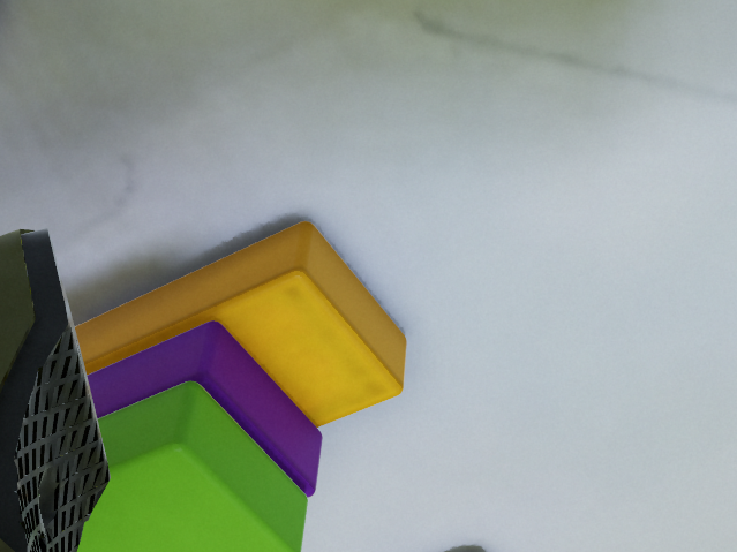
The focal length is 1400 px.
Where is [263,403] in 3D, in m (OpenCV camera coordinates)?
(-0.016, 0.019, 0.207)

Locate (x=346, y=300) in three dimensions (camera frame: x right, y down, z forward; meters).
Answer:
(-0.003, 0.004, 0.209)

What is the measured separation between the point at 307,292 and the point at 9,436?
0.10 metres

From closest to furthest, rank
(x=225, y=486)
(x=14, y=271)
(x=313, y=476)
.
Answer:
(x=14, y=271) → (x=225, y=486) → (x=313, y=476)

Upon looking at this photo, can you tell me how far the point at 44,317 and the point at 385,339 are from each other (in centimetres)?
10.4

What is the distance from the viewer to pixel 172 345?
0.678 ft

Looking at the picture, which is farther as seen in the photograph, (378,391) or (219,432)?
(378,391)

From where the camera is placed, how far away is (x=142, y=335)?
0.694 ft

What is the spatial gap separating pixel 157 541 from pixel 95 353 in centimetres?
3.3

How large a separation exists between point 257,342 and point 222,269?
0.01 meters

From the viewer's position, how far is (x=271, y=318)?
206 millimetres

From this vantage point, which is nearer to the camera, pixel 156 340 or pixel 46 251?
pixel 46 251

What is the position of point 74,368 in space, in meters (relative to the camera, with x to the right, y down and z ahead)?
(-0.025, 0.008, 0.119)

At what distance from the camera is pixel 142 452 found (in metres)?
0.19

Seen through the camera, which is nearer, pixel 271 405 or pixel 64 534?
pixel 64 534

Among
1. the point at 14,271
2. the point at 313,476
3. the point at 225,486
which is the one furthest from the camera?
the point at 313,476

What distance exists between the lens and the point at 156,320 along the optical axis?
212 mm

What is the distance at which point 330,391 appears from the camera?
21.5 cm

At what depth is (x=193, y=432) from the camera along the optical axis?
188 millimetres

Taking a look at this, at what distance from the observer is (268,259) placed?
0.21 metres

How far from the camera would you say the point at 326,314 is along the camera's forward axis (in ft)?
0.67

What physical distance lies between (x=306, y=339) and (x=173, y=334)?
20 mm
